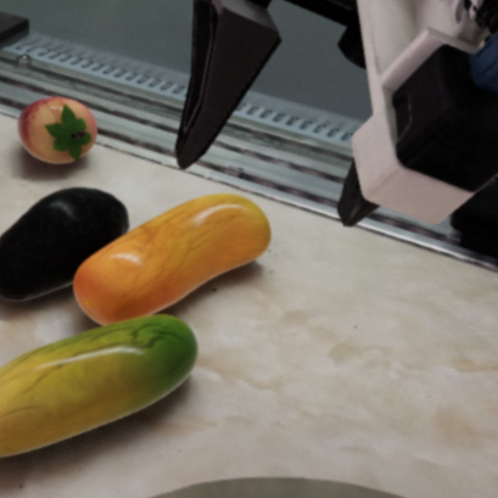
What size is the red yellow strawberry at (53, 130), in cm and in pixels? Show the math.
Actual size ≈ 5.3 cm
Endpoints: (17, 130), (97, 130)
Apparent size = 97 − 17 = 80 px
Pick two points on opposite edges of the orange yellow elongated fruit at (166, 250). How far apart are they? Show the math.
Actual size ≈ 4.6 cm
Endpoints: (150, 219), (189, 292)
Apparent size = √((189 − 150)² + (292 − 219)²) = 83 px
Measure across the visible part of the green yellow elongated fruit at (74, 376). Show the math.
Actual size ≈ 4.4 cm
Endpoints: (60, 339), (94, 428)
Apparent size = √((94 − 60)² + (428 − 339)²) = 95 px
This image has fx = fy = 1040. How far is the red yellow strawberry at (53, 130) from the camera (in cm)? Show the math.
Depth = focal length × actual size / apparent size = 1040 × 5.3 / 80 = 68.9 cm
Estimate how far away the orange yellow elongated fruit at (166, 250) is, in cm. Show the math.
Depth = focal length × actual size / apparent size = 1040 × 4.6 / 83 = 57.6 cm
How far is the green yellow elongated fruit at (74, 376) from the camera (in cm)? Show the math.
Depth = focal length × actual size / apparent size = 1040 × 4.4 / 95 = 48.2 cm
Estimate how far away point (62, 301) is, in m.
0.58
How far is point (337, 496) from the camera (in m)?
0.39
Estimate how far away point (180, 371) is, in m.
0.50
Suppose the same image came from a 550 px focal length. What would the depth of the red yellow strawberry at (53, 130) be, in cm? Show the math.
Depth = focal length × actual size / apparent size = 550 × 5.3 / 80 = 36.4 cm
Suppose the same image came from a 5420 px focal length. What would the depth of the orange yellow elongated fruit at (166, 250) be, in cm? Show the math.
Depth = focal length × actual size / apparent size = 5420 × 4.6 / 83 = 300.4 cm
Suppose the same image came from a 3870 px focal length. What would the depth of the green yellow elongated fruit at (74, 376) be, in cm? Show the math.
Depth = focal length × actual size / apparent size = 3870 × 4.4 / 95 = 179.2 cm
